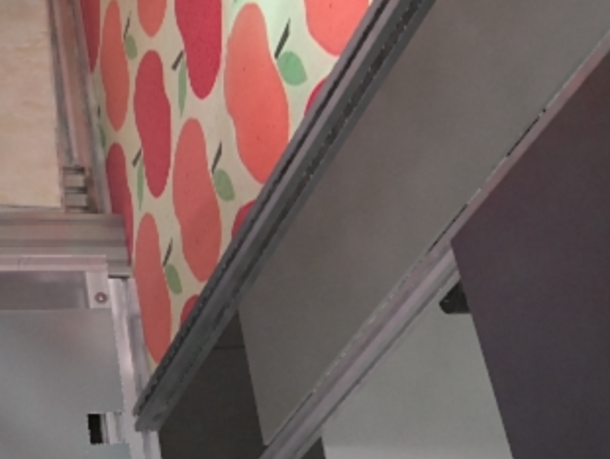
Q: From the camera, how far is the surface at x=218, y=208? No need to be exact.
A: 139 cm
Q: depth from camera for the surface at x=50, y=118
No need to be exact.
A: 177 cm
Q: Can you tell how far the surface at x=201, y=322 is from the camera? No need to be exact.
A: 136 cm
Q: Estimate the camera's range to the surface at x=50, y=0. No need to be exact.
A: 191 cm
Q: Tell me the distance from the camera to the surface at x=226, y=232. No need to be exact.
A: 137 cm
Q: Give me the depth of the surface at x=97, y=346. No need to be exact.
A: 162 cm
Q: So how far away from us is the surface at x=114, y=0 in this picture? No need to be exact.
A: 177 cm
